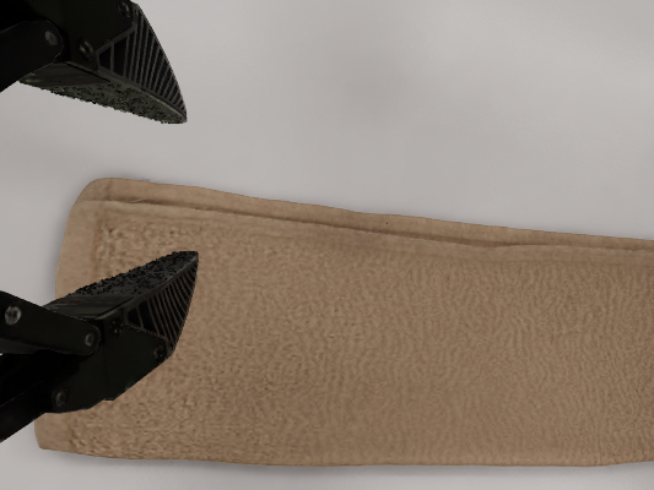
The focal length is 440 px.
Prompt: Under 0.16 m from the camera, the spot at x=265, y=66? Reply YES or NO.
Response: NO

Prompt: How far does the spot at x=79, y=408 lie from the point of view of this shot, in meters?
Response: 0.116 m

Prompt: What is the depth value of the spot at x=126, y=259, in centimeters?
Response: 28.0 cm

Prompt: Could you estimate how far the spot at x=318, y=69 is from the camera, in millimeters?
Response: 319 mm

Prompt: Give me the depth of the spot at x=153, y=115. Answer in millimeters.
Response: 179 mm

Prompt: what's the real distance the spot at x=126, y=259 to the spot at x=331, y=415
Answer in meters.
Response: 0.162 m

